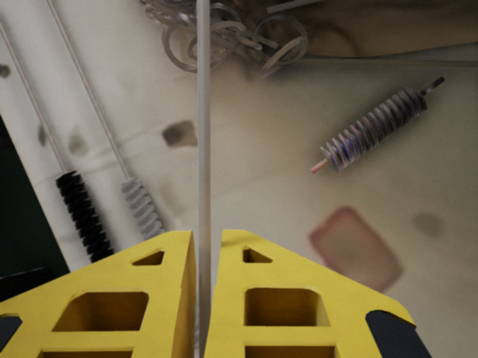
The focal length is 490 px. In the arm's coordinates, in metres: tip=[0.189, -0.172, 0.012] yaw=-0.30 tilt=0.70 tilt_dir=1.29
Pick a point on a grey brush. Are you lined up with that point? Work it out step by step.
Grey brush: pixel (149, 227)
Going straight down, the gripper lands at: (229, 206)
Gap right in the picture ≈ -0.030 m
Gap up in the picture ≈ -0.007 m
Picture right, in the arm's axes = (cos(yaw), sin(yaw)) = (cos(-0.30), sin(-0.30)) = (0.955, -0.296)
Picture up, in the arm's axes = (-sin(yaw), cos(yaw)) = (0.296, 0.955)
Move = gap right * picture right + gap up * picture up = -0.030 * (0.955, -0.296) + (-0.007) * (0.296, 0.955) = (-0.031, 0.002) m
New position = tip + move = (0.189, -0.172) + (-0.031, 0.002) = (0.158, -0.170) m
Length of the move = sqrt((-0.031)^2 + 0.002^2) = 0.031 m
Lined up (within 0.02 m)? 0.031 >= 0.02, so no
